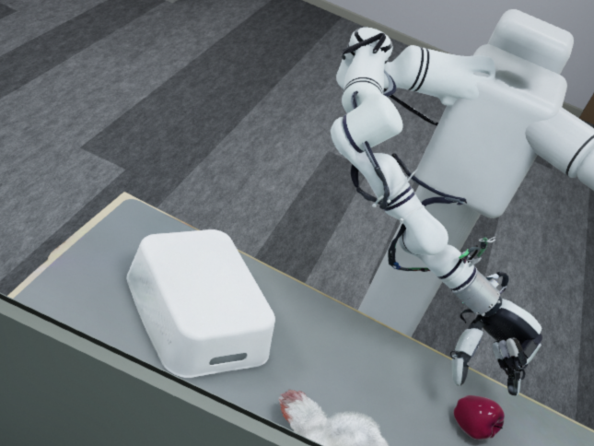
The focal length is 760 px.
**Looking at the picture, what's the actual width of the red apple at pixel (479, 422)? Use metres.**
The physical width of the red apple at pixel (479, 422) comes out to 0.08 metres.

**How distant is the red apple at pixel (479, 422) from the white box at pixel (186, 304)? Use metres.**
The actual distance between the white box at pixel (186, 304) and the red apple at pixel (479, 422) is close to 0.55 metres.

**What's the actual width of the white box at pixel (186, 304)? Use metres.**
The white box at pixel (186, 304) is roughly 0.21 metres across.

